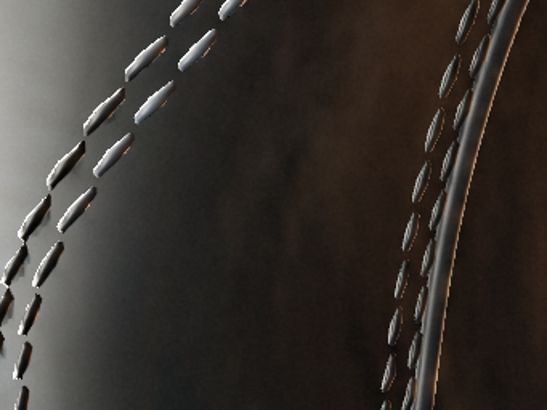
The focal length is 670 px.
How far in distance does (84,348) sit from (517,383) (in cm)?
2.9

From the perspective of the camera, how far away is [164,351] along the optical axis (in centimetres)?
3.7

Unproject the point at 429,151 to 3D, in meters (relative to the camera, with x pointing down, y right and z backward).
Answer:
(-0.003, 0.009, -0.038)

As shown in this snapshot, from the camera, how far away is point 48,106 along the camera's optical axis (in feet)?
0.115

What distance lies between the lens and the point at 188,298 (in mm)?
37

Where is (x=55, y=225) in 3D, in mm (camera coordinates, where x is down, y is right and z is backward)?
(1, -11, -36)

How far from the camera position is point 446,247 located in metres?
0.040

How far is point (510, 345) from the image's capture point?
44 mm

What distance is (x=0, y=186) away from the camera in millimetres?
36

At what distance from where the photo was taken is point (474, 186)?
0.040 meters

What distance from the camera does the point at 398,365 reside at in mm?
41

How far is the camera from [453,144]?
1.50 inches

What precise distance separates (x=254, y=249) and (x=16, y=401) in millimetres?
15

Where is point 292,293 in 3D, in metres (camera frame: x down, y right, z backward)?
(0.005, 0.001, -0.038)

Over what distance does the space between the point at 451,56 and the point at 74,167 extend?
21 mm
